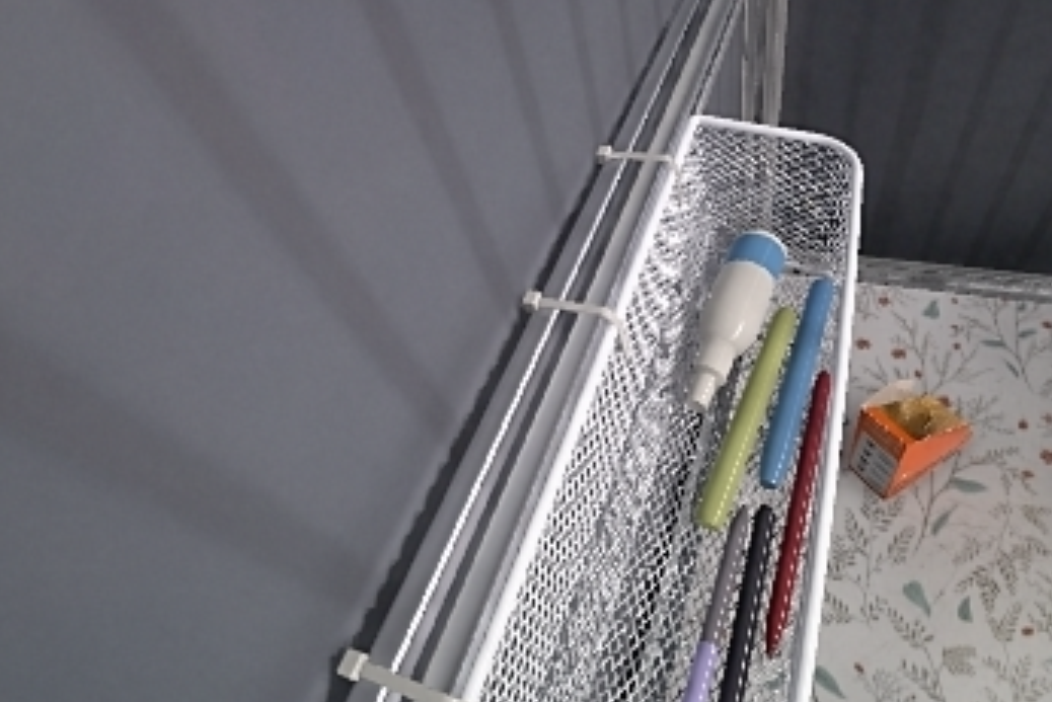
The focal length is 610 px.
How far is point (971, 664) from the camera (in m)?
0.530
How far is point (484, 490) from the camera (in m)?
0.210
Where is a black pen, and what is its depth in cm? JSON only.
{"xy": [728, 700], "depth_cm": 23.6}
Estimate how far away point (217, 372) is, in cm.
12.6
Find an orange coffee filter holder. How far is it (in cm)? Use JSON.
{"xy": [895, 466], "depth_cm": 57.2}
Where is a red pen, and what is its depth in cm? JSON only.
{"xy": [795, 509], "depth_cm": 27.9}
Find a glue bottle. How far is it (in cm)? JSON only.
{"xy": [728, 335], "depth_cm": 31.5}
